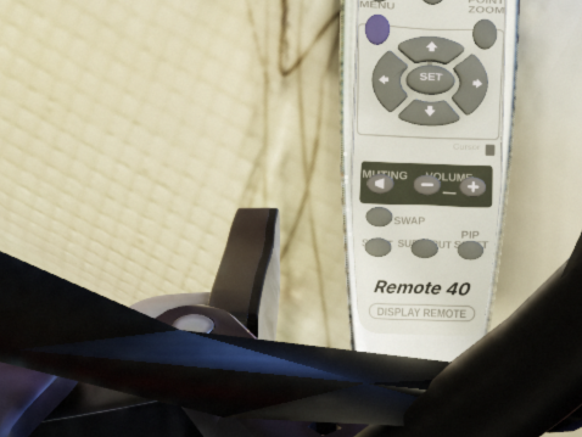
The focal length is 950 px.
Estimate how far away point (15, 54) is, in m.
0.27
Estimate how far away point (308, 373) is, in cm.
4.2
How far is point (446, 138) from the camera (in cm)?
24.7
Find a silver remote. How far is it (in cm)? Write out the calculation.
Pixel: (414, 43)
Edge pixels: (338, 74), (517, 78)
Span in the image = sqrt((517 - 338)^2 + (78 - 74)^2) = 179 px
Actual span ≈ 4.7 cm
Depth = focal length * actual span / span in the image = 950 * 4.7 / 179 = 24.9 cm
